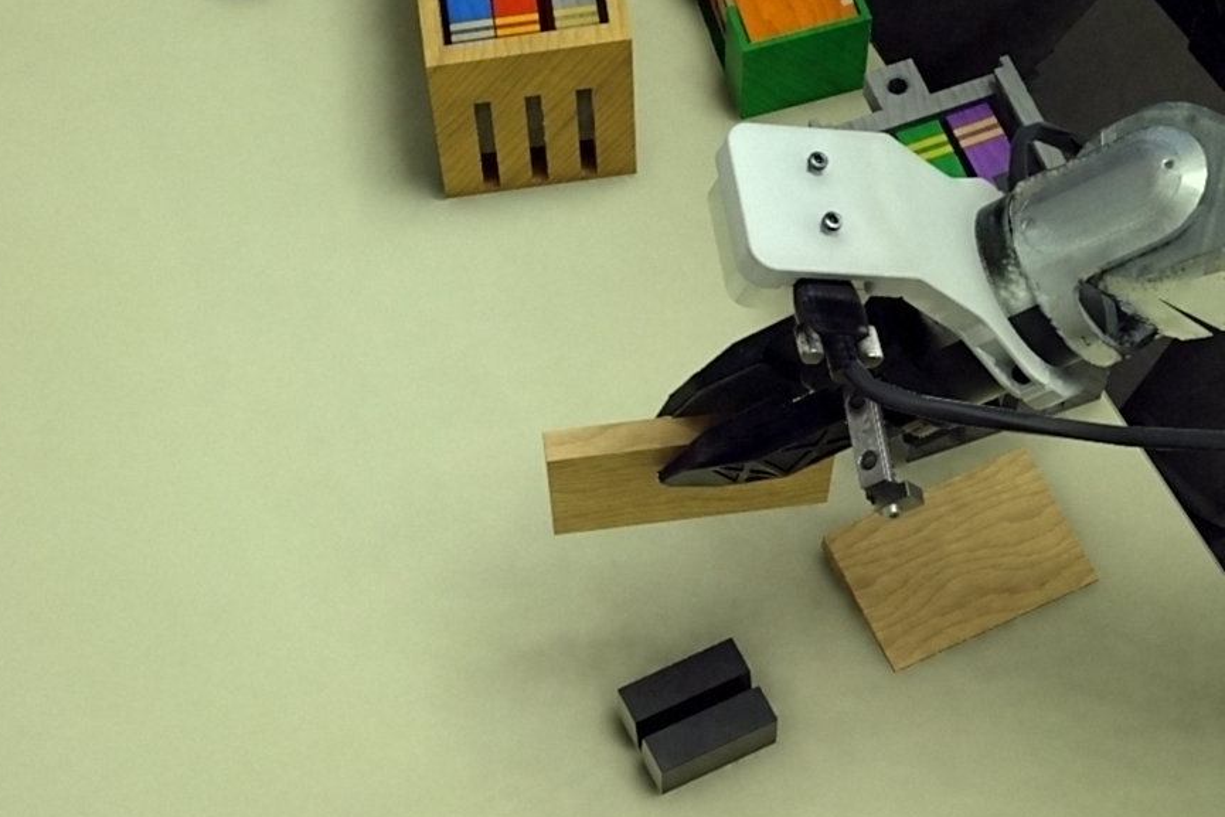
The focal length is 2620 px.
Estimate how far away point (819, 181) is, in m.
0.711
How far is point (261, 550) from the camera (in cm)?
96.7
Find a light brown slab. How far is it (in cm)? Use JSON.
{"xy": [967, 545], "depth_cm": 92.4}
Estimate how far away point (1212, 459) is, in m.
1.129
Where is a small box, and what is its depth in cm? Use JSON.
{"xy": [815, 53], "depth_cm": 99.9}
